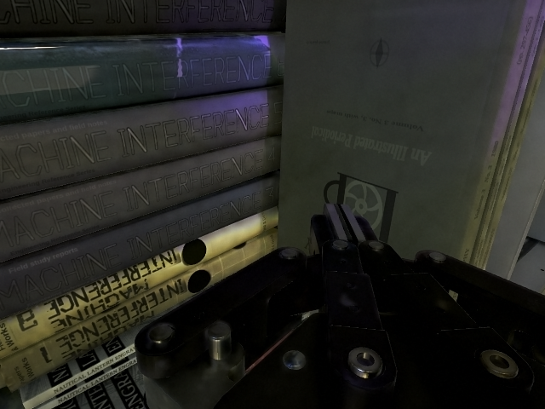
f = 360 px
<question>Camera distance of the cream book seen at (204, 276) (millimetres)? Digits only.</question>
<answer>335</answer>
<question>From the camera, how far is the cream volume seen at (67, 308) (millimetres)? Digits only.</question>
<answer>264</answer>
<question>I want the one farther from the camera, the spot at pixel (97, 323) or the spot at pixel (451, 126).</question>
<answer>spot at pixel (97, 323)</answer>
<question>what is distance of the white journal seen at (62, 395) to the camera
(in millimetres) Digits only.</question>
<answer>270</answer>
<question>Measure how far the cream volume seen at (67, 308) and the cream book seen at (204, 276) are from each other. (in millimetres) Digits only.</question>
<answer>113</answer>
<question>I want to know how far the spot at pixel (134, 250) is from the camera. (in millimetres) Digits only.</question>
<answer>281</answer>
